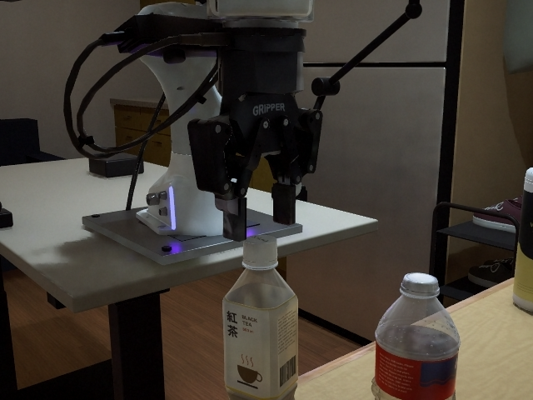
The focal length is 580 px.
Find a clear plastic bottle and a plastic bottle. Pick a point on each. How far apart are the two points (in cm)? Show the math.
Clear plastic bottle: at (421, 367), depth ≈ 44.6 cm
Plastic bottle: at (268, 322), depth ≈ 49.6 cm
Gap across the image ≈ 12.0 cm
Depth gap = 49.6 − 44.6 = 5.0 cm
Total distance = √(gap across the image² + depth gap²) = √(12.0² + 5.0²) = 13.0 cm
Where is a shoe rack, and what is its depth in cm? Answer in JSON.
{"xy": [469, 229], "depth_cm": 198.8}
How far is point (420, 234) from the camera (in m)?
2.064
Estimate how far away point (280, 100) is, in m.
0.489
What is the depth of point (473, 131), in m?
2.075
